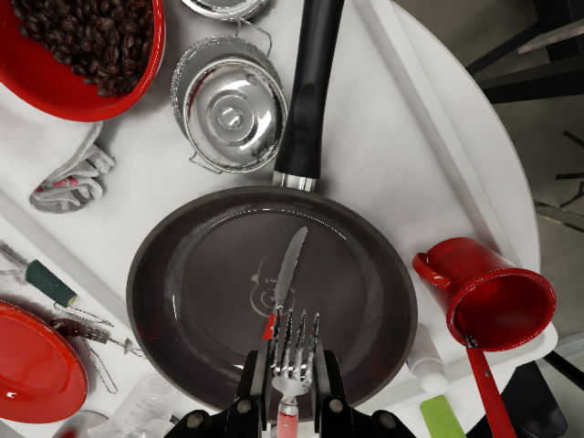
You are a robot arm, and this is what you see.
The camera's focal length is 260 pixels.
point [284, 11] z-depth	224 mm
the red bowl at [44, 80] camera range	228 mm
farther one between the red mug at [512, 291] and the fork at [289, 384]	the red mug
